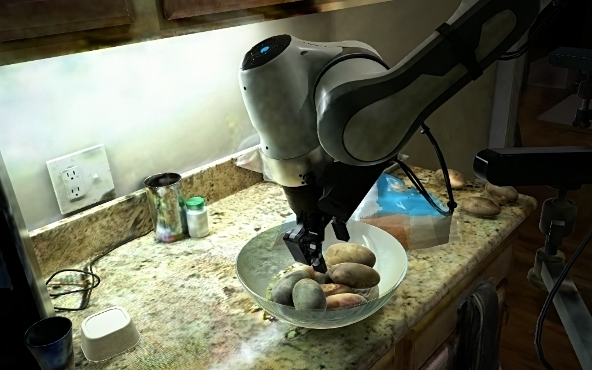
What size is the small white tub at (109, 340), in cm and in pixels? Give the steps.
Physical size ≈ 9.4 cm
Edges: (80, 345), (133, 322)
Apparent size = √((133 - 80)² + (345 - 322)²) = 58 px
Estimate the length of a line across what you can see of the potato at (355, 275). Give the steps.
Physical size ≈ 9.2 cm
Edges: (328, 271), (380, 280)
Apparent size = √((380 - 328)² + (280 - 271)²) = 53 px
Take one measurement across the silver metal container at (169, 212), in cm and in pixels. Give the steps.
Physical size ≈ 16.0 cm
Edges: (161, 173), (176, 241)
Apparent size = √((176 - 161)² + (241 - 173)²) = 70 px
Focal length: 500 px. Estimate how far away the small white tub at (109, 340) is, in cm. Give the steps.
Depth = focal length × physical size / apparent size = 500 × 9.4 / 58 = 81.0 cm
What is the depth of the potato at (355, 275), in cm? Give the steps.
Depth = focal length × physical size / apparent size = 500 × 9.2 / 53 = 86.8 cm
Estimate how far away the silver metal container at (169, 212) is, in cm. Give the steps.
Depth = focal length × physical size / apparent size = 500 × 16.0 / 70 = 114.3 cm
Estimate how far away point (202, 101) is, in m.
1.222
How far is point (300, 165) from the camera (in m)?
0.623
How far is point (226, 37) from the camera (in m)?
1.228
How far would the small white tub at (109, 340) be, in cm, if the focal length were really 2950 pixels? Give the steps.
Depth = focal length × physical size / apparent size = 2950 × 9.4 / 58 = 478.1 cm
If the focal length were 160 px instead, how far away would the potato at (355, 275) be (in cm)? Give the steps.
Depth = focal length × physical size / apparent size = 160 × 9.2 / 53 = 27.8 cm
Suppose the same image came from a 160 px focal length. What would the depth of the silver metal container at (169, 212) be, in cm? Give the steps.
Depth = focal length × physical size / apparent size = 160 × 16.0 / 70 = 36.6 cm
